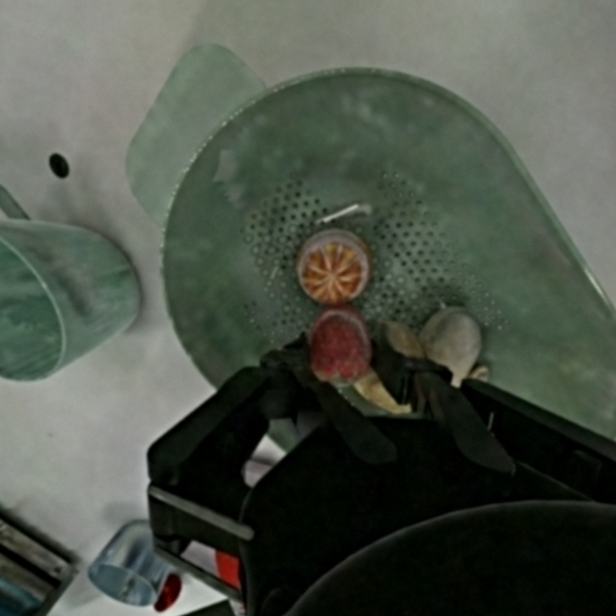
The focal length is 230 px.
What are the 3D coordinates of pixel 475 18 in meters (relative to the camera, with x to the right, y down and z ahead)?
(0.101, -0.177, 0.149)

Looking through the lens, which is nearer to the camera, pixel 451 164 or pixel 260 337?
pixel 451 164

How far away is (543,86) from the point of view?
0.157m

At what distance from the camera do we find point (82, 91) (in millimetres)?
179

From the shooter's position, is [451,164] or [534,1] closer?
[451,164]

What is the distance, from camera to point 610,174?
6.62 inches

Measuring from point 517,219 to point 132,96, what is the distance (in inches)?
10.67

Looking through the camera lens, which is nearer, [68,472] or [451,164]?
[451,164]

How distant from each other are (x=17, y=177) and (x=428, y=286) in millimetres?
382

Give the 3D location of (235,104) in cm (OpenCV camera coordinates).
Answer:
(-2.9, -8.0, 9.2)

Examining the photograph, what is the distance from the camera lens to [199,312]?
147 millimetres

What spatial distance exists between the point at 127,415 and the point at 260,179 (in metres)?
0.335

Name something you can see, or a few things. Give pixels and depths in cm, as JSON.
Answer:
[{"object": "green cup", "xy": [81, 289], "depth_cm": 16.5}, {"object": "pink red strawberry", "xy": [351, 354], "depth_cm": 15.8}, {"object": "small blue bowl", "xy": [133, 576], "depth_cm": 36.9}]

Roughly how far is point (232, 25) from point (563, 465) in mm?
287

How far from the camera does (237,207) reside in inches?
6.14

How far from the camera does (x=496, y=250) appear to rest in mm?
137

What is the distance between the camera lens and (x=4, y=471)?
0.361 meters

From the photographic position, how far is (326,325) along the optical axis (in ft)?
0.541
